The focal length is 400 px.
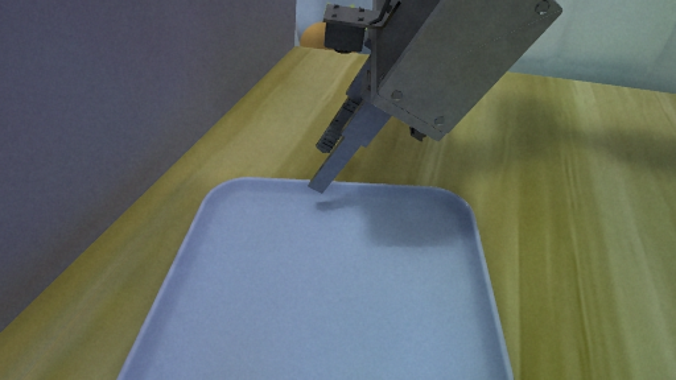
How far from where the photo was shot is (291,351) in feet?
0.78

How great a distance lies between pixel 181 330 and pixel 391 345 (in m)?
0.13

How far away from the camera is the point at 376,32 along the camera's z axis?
0.819ft

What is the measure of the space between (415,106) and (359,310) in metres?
0.14

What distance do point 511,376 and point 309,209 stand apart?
181mm

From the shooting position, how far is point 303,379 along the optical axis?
22.5 centimetres

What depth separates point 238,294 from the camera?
26.6cm

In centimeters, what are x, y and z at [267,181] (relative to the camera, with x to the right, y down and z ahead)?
(-5.9, -0.7, 33.9)

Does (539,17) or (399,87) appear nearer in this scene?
(539,17)

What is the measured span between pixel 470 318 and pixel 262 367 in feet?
0.43

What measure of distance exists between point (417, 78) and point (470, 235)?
154mm

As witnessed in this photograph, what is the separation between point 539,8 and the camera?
16.1 cm

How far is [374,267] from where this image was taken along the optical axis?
283 millimetres

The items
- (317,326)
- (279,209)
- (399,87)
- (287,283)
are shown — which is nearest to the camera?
(399,87)

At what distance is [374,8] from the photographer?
292mm

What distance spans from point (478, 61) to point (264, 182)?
0.689 ft

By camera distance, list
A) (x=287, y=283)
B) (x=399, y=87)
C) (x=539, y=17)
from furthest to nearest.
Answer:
(x=287, y=283) → (x=399, y=87) → (x=539, y=17)

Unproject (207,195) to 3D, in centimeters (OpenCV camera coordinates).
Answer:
(-10.4, 0.5, 32.3)

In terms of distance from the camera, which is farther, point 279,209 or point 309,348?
point 279,209

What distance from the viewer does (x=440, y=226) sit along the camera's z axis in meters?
0.31

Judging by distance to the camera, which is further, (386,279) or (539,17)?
(386,279)

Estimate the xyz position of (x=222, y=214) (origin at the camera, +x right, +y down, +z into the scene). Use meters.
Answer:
(-0.092, 0.020, 0.322)

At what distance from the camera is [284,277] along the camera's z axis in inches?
10.89
